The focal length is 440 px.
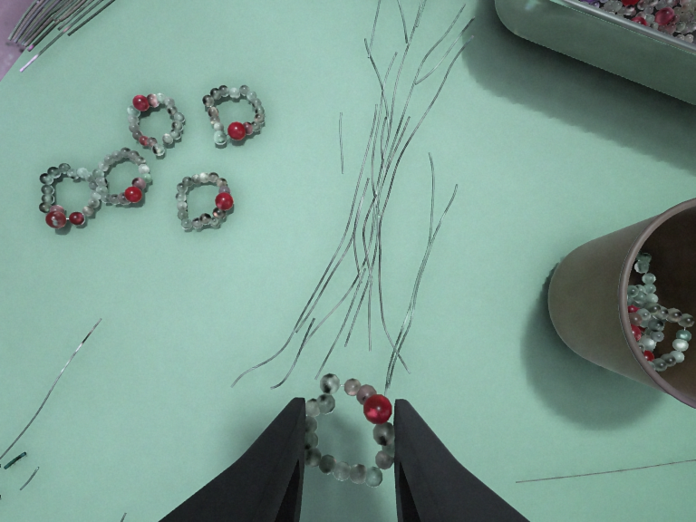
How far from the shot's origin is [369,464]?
190 mm

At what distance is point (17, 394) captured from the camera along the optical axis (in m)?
0.192

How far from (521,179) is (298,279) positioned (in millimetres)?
111

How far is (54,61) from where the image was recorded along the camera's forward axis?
204 millimetres

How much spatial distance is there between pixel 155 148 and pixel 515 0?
16.2 centimetres

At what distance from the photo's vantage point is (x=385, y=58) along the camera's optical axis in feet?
0.668

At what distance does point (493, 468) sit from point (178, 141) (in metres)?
0.202

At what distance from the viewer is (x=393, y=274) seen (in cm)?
19.6

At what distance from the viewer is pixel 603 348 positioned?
149 millimetres

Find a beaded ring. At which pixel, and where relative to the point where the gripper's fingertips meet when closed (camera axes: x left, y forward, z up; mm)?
[372,409], offset (-6, -4, 4)

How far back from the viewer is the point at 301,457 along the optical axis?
0.104m

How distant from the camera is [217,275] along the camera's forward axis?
19.6 cm

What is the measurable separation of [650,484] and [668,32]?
201 mm

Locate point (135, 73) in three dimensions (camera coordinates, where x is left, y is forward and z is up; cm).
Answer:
(9.9, 20.3, 8.7)

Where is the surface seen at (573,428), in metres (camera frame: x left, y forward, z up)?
(-0.098, 0.191, -0.073)
